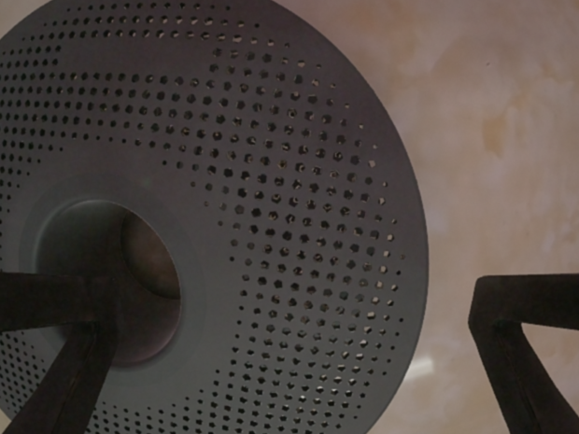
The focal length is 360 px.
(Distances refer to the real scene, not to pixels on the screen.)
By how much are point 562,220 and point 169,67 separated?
0.643 ft

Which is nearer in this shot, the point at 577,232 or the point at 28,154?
the point at 28,154

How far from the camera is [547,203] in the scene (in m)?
0.157

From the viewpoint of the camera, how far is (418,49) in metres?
0.150

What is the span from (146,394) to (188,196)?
2.72 inches

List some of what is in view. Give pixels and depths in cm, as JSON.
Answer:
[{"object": "dark grey spool", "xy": [68, 159], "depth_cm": 9.6}]

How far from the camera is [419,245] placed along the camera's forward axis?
9.5cm

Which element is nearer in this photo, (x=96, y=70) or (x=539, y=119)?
(x=96, y=70)

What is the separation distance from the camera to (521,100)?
0.150 meters

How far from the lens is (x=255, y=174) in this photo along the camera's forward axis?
0.311 ft

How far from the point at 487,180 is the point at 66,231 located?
18.3 centimetres

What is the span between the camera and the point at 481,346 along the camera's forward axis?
7.8 centimetres

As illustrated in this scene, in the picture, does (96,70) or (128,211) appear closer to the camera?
(96,70)

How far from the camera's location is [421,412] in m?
0.176

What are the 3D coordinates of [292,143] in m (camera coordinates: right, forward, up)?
(0.001, 0.093, 0.019)

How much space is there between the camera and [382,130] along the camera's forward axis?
0.301 feet

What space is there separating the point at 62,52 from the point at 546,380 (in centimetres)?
15.8

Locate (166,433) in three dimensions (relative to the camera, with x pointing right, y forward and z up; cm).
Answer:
(-4.4, 10.8, -7.6)
